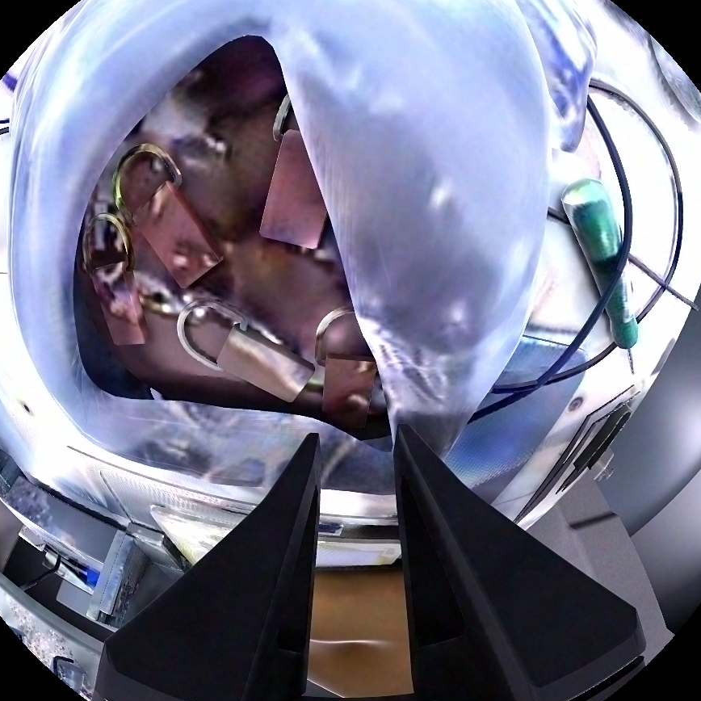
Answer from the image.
What's the straight distance from the surface at (175, 166) over to the green screwdriver at pixel (593, 203) in centimeters? Number only.
13.1
depth of the surface at (631, 308)
Give it in centimeters. Number only.
9.4
i need the depth for the surface at (387, 547)
Give it in centimeters. Number only.
21.2
camera to the green screwdriver at pixel (593, 203) distance pls
Give it in centimeters. Number only.
7.1
Does the surface at (164, 310) lie farther from the camera than the surface at (398, 312)? Return a boolean.
True
